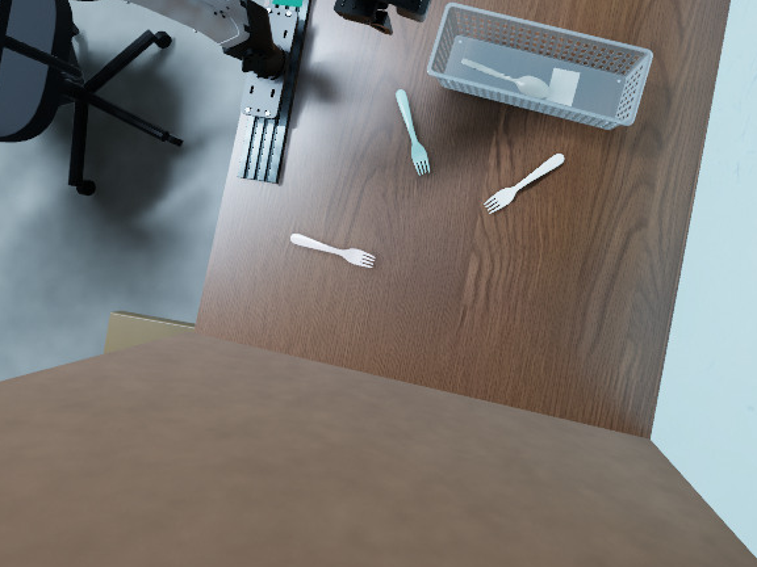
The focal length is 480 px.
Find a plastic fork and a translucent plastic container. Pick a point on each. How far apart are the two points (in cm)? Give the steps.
Plastic fork: pixel (557, 160), depth ≈ 84.7 cm
Translucent plastic container: pixel (578, 80), depth ≈ 85.4 cm
Gap in the image plane ≈ 14.8 cm
Depth gap = 85.4 − 84.7 = 0.7 cm
Distance = √(gap in the image plane² + depth gap²) = √(14.8² + 0.7²) = 14.8 cm
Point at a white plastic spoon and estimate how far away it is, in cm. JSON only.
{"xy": [538, 89], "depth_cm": 84.8}
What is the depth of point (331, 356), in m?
0.87
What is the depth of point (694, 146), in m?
0.83
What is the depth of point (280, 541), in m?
0.38
